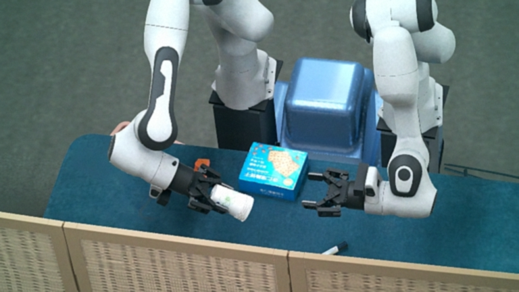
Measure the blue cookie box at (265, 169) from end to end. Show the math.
True span ≈ 17.2 cm
Endpoints: (243, 165), (304, 177)
Apparent span = sqrt((304 - 243)^2 + (177 - 165)^2) = 62 px
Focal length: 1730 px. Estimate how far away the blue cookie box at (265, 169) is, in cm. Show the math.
Distance from the camera = focal length * true span / apparent span = 1730 * 17.2 / 62 = 479.9 cm
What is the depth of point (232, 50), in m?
4.852
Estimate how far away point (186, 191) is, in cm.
444.1
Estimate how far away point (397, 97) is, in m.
4.303
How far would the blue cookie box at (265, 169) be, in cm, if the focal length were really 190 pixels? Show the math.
Distance from the camera = focal length * true span / apparent span = 190 * 17.2 / 62 = 52.7 cm
